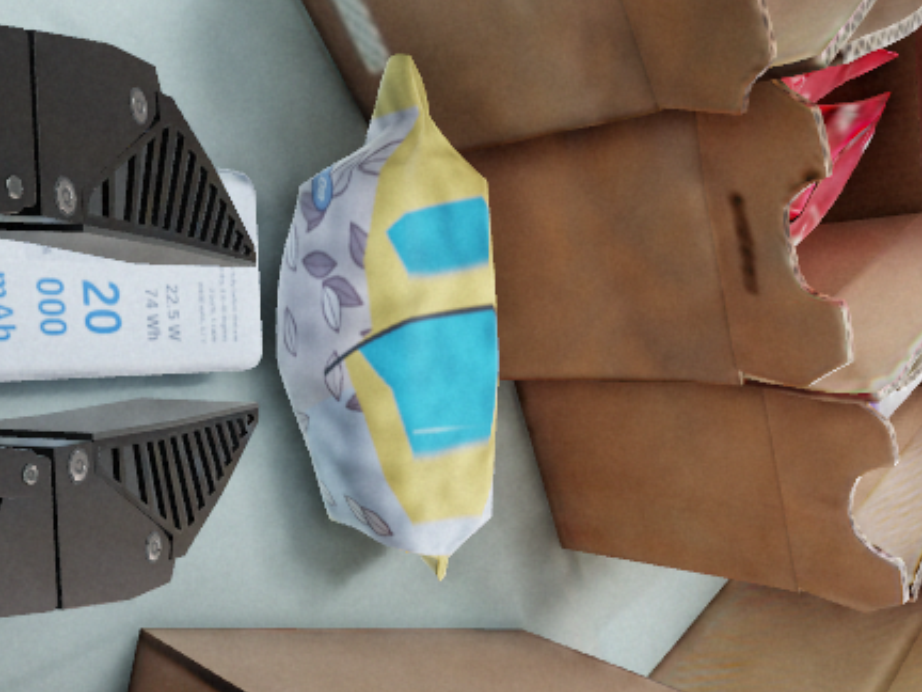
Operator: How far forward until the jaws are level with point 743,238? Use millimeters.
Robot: 132
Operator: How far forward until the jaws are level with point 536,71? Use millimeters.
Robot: 134
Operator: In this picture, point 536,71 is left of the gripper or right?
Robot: right
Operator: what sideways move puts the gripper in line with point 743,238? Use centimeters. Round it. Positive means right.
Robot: +14
